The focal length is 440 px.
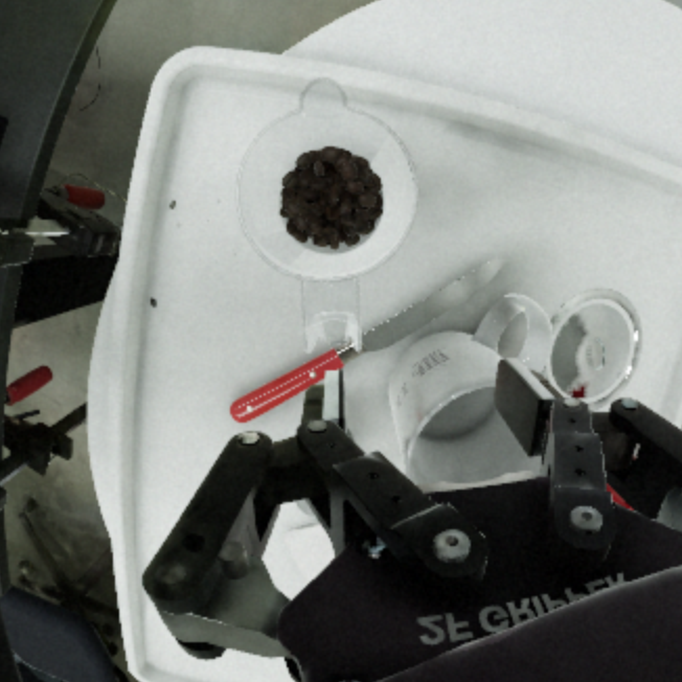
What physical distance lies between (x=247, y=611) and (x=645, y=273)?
13.30 inches

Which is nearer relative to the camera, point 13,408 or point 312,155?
point 312,155

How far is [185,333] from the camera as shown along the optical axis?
28.9 centimetres

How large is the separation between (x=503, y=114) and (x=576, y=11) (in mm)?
137

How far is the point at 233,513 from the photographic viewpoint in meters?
0.088

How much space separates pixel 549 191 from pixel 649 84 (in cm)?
14.3

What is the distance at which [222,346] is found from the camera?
0.954ft

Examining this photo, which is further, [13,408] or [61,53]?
[13,408]

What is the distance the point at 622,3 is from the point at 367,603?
41.5 centimetres

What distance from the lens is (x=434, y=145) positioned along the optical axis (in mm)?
255

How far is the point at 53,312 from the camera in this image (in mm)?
406

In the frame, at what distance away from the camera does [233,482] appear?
9.8cm

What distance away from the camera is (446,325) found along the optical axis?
286 millimetres

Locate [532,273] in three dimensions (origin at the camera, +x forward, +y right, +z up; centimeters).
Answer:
(27.6, 13.1, 4.3)

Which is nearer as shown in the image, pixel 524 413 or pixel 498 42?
pixel 524 413

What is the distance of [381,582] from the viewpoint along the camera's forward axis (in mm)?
72

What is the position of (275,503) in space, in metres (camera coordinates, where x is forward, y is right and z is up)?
(0.115, -0.018, -0.045)
